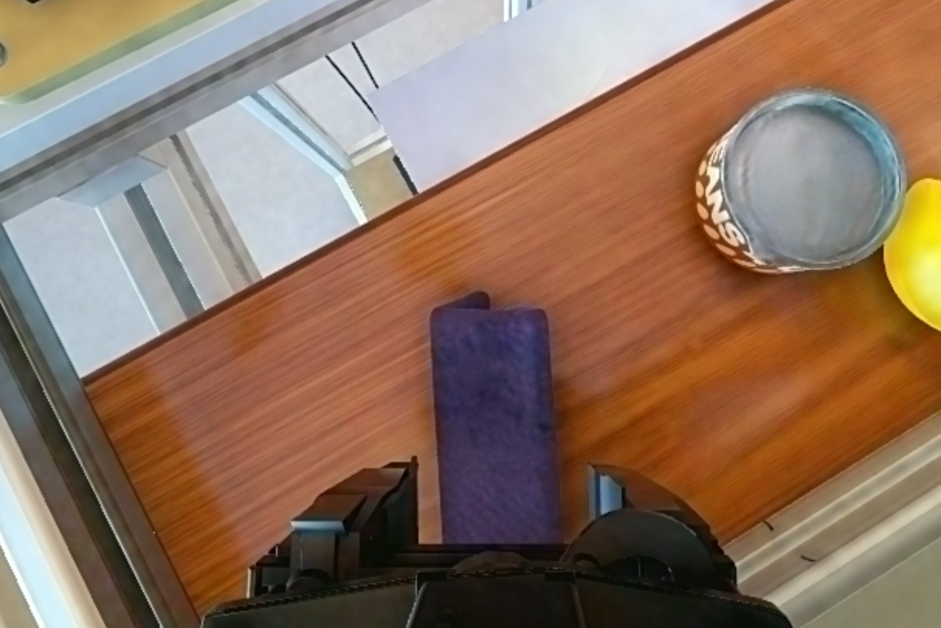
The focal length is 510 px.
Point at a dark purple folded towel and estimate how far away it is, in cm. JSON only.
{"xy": [512, 405], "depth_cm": 16.8}
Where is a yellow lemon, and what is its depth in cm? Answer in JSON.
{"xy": [929, 255], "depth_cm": 17.9}
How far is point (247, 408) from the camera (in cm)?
20.1
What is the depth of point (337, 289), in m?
0.207
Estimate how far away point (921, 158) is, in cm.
21.7
